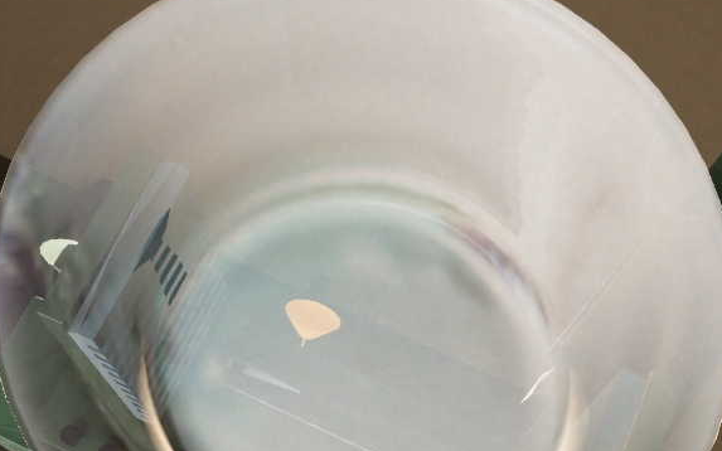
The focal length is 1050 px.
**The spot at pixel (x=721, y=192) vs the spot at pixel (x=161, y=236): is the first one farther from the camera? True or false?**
True.

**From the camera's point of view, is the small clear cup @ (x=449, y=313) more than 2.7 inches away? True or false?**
True.

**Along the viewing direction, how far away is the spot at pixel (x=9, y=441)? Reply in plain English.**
Approximately 8.1 inches.

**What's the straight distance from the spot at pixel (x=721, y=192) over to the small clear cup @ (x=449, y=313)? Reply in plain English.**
Approximately 15.0 inches.

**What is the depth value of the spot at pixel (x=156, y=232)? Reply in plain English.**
It's roughly 4.9 inches from the lens.

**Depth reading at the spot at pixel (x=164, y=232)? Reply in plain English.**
It's 5.0 inches away.

